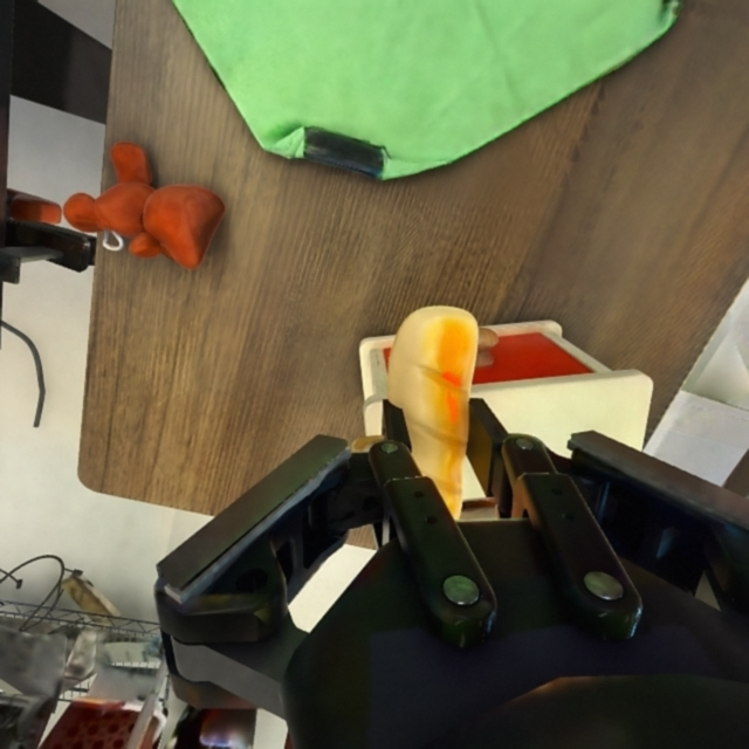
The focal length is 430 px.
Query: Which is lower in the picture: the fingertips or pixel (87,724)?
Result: Pixel (87,724)
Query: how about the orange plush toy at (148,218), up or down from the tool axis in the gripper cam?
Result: Up
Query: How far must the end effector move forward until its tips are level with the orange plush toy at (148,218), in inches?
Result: About 4.3 in
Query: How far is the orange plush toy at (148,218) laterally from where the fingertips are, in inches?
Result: Left: 5.8 in
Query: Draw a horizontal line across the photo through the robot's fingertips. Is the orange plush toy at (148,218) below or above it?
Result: Above
